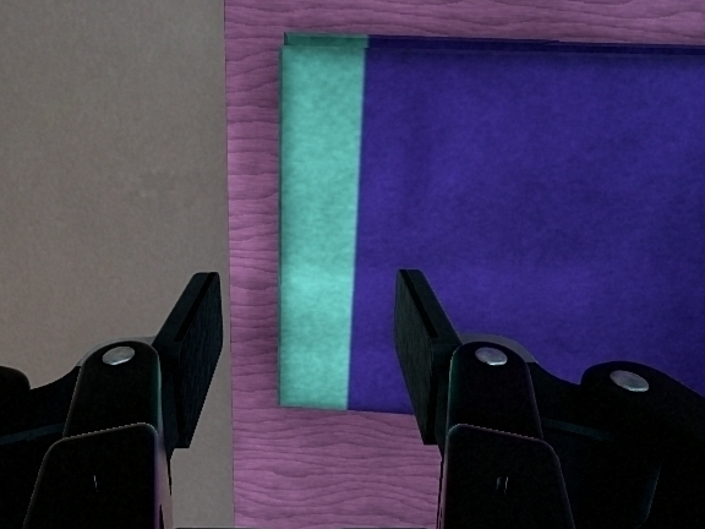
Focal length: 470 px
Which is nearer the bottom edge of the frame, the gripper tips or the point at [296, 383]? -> The point at [296, 383]
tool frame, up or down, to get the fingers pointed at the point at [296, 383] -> Down
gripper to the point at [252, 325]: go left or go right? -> Left
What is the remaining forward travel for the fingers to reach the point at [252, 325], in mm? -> Around 37 mm
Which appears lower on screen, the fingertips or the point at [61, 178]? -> The fingertips
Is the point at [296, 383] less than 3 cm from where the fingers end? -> No
